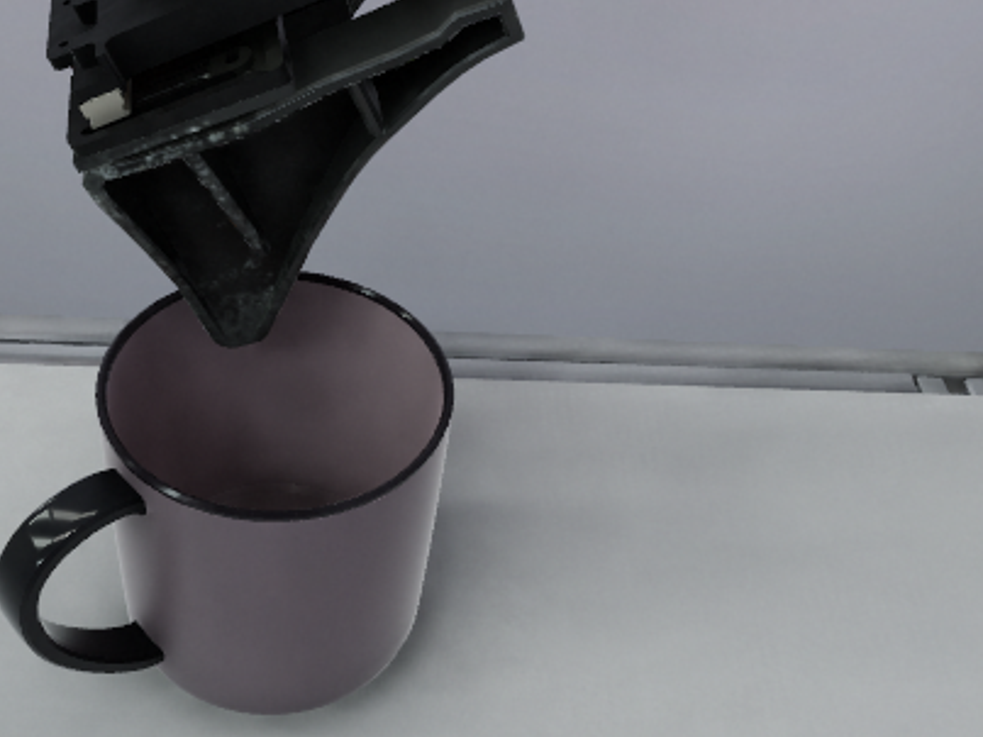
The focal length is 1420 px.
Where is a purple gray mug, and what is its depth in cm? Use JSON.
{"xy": [320, 467], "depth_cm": 43.6}
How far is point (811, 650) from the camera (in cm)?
41.5
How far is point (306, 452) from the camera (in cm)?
43.4
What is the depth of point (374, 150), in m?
0.32
